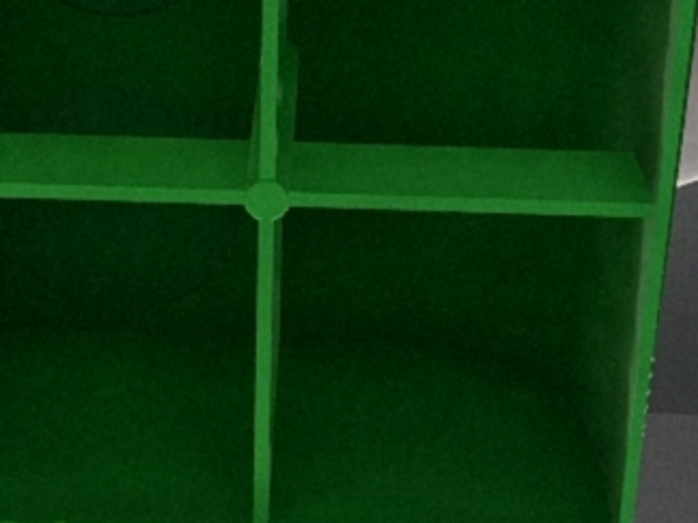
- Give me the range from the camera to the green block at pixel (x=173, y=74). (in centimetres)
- About 17.4 centimetres from the camera.
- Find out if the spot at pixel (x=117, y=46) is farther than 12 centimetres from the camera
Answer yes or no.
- Yes.
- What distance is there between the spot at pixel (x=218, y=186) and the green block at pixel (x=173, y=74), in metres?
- My estimate is 0.034 metres.
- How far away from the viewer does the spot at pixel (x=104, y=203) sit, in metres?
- 0.181 metres or so.
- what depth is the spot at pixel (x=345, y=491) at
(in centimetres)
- That's 16.0 centimetres.
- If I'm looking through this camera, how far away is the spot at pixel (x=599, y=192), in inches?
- It's about 5.7 inches away.
